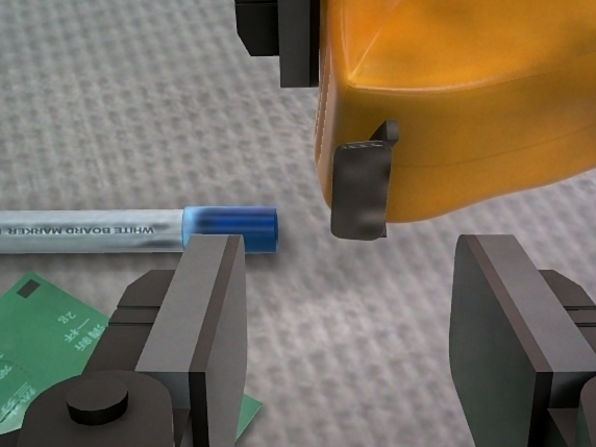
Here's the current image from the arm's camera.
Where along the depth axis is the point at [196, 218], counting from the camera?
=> 276mm.
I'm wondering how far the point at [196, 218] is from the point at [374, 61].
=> 183mm.
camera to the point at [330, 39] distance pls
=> 104mm.
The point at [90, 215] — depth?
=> 279mm.
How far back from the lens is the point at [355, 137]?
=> 106mm.
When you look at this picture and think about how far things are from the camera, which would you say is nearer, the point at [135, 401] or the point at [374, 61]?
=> The point at [135, 401].
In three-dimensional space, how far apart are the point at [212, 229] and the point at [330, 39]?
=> 175mm.
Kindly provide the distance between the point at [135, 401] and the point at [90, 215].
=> 220mm.
